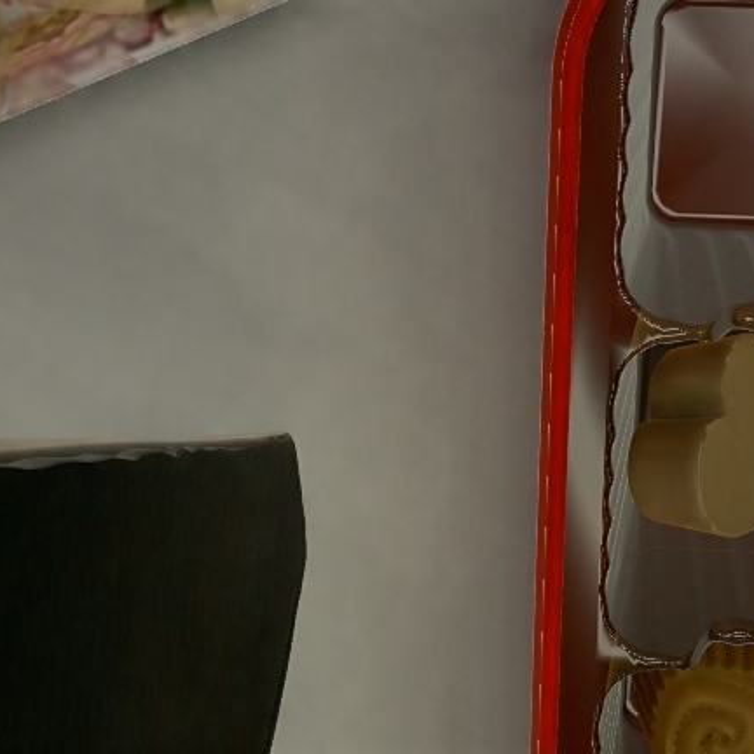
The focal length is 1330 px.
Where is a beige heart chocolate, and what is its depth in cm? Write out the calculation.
Position in the image: (706, 458)
Edge pixels: (692, 346), (719, 535)
Size in pixels = √((719 - 692)² + (535 - 346)²) = 191 px
Real size ≈ 2.8 cm
Distance from the camera = focal length · real size / size in pixels = 1330 · 2.8 / 191 = 19.5 cm
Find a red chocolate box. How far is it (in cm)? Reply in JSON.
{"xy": [566, 60], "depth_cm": 13.9}
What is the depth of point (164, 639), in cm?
6.8
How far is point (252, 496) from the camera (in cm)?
8.7
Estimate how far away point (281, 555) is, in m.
0.10
